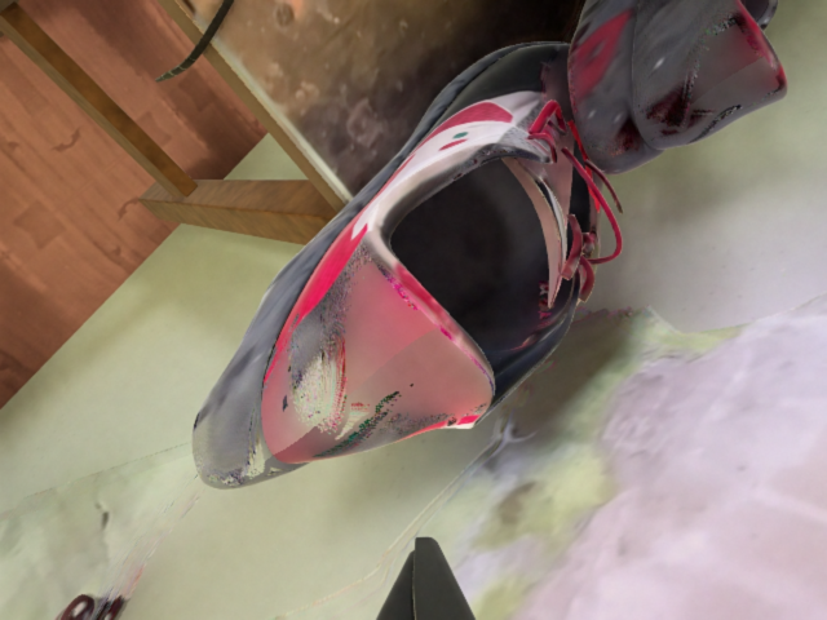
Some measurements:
1. Checking: how far is the black shoelace from my camera right now?
(A) 161 mm
(B) 301 mm
(B)
2. In the wrist camera, up or down from the end effector centerline, how far is the black shoelace?
(A) up by 83 mm
(B) down by 83 mm
(A)
3. Would the gripper still be short of the grey red shoe at pixel (490, 206) after advancing 100 mm in the direction it points?
(A) No
(B) Yes
(B)
4. what sideways move puts the gripper in line with the black shoelace?
(A) left by 101 mm
(B) right by 101 mm
(A)
5. If I wanted my jaws lined up with the grey red shoe at pixel (490, 206), how far would I slide sideways?
(A) right by 38 mm
(B) left by 38 mm
(A)
